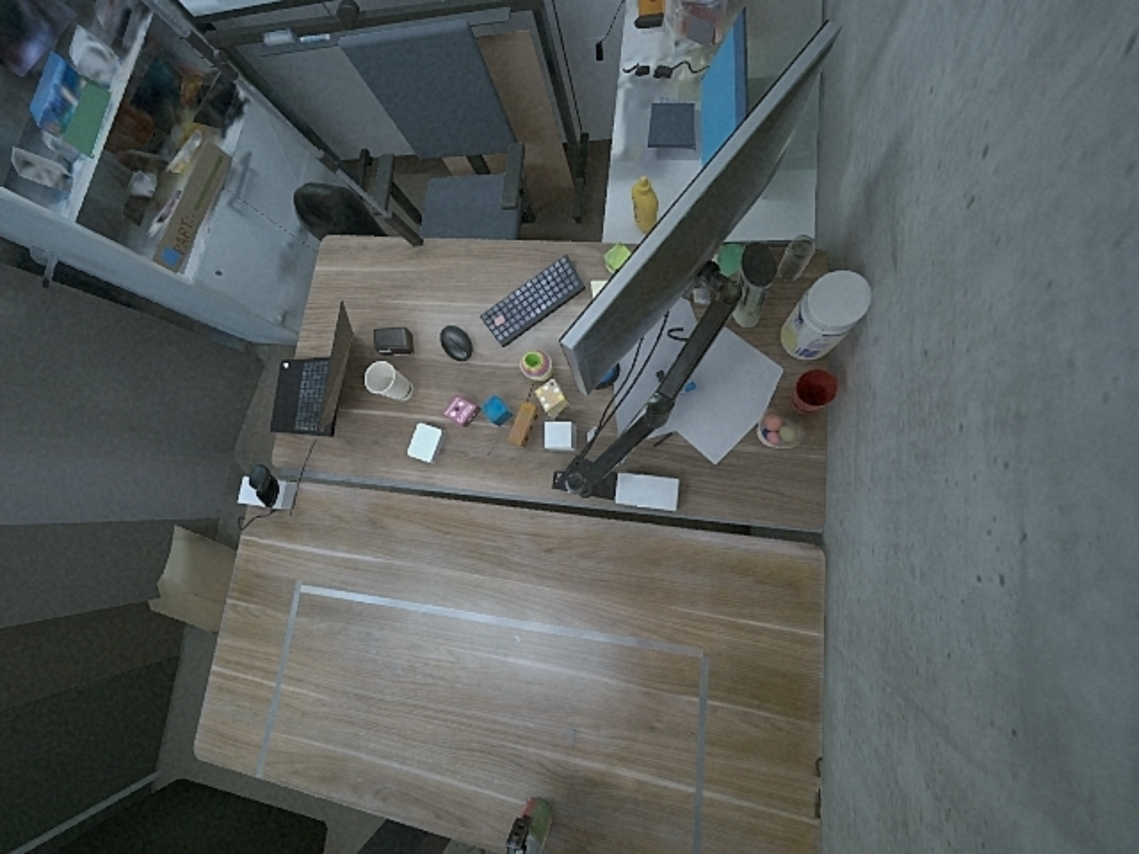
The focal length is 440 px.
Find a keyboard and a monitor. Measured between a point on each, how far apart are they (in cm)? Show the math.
Keyboard: pixel (531, 296), depth ≈ 119.2 cm
Monitor: pixel (700, 210), depth ≈ 65.9 cm
Gap in the image plane ≈ 30.0 cm
Depth gap = 119.2 - 65.9 = 53.3 cm
Total distance = √(gap in the image plane² + depth gap²) = √(30.0² + 53.3²) = 61.2 cm
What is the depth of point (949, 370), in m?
0.578
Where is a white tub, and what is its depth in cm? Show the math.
Position in the image: (810, 338)
Edges: (787, 352), (862, 277)
Apparent span = √((862 - 787)² + (352 - 277)²) = 106 px
Actual span ≈ 21.9 cm
Depth = focal length · actual span / apparent span = 440 · 21.9 / 106 = 90.9 cm
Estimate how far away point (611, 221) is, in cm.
134.8
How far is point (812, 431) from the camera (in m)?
1.006
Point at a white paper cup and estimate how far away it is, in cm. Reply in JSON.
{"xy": [387, 378], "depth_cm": 121.2}
